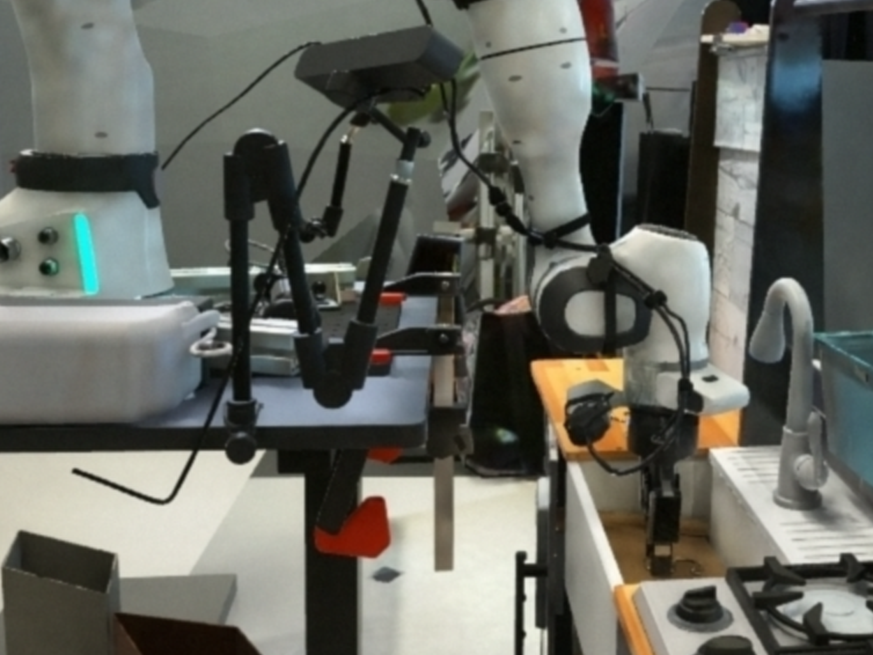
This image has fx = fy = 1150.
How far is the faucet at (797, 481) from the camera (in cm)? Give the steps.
Physical span ≈ 7.8 cm
Edges: (797, 431), (797, 510)
Apparent span = 510 - 431 = 79 px
Depth = focal length · physical span / apparent span = 1150 · 7.8 / 79 = 113.5 cm
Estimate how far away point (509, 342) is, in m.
2.763
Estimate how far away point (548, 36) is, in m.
1.084
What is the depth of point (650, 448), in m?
1.165
